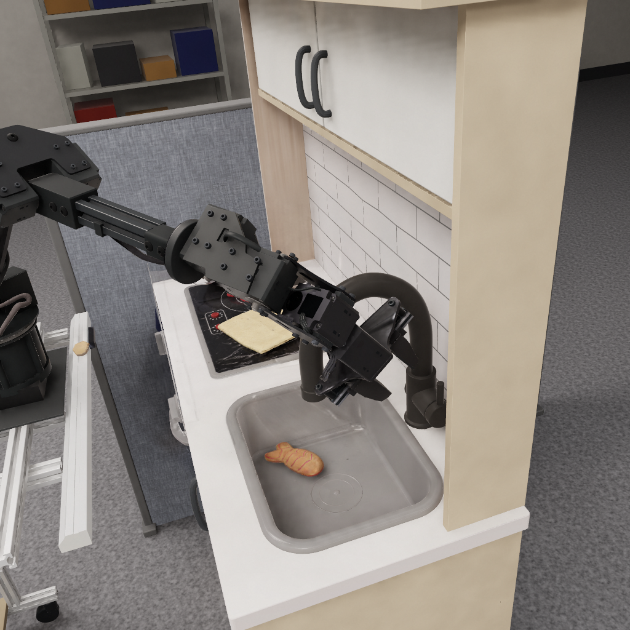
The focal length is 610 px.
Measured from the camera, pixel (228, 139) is one hundred five centimetres away.
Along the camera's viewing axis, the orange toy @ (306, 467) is sixty-nine centimetres out.
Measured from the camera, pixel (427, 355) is sixty-two centimetres away.
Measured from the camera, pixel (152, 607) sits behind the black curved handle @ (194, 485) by fifty centimetres.
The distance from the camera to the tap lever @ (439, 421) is sixty-two centimetres.
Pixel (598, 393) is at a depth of one hundred sixty-seven centimetres.
